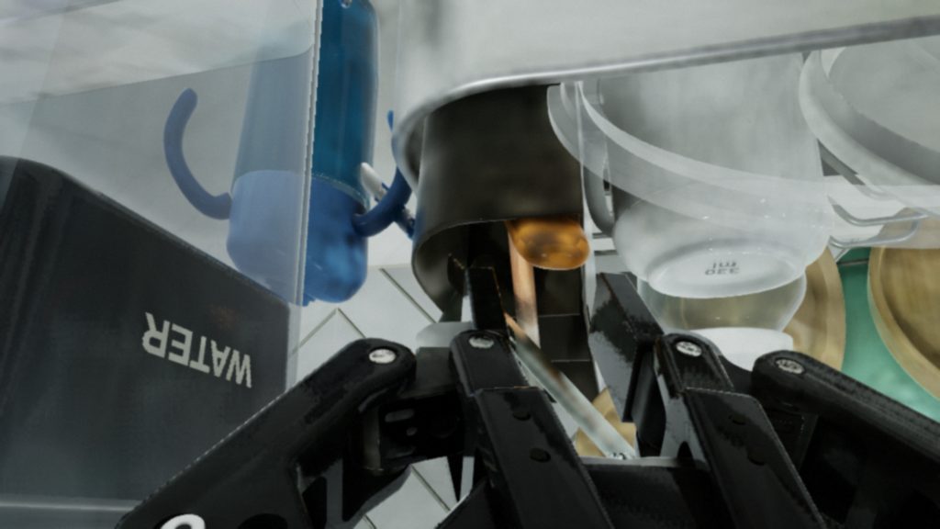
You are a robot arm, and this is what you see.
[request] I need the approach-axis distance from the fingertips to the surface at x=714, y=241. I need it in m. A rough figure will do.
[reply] approximately 0.06 m
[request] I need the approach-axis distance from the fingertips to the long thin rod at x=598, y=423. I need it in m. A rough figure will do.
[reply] approximately 0.03 m
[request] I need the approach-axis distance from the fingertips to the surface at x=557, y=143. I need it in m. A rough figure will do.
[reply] approximately 0.03 m
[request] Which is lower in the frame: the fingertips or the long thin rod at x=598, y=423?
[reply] the long thin rod at x=598, y=423
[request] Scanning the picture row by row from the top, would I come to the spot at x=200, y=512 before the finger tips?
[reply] no
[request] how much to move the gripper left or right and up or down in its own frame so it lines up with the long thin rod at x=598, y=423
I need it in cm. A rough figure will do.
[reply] right by 3 cm, then down by 6 cm
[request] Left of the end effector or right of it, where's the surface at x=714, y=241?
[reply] right
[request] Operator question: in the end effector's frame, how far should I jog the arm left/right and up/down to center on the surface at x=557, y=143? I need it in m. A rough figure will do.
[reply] right by 0.01 m, then up by 0.04 m
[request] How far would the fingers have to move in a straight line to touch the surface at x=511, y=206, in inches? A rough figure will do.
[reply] approximately 1 in
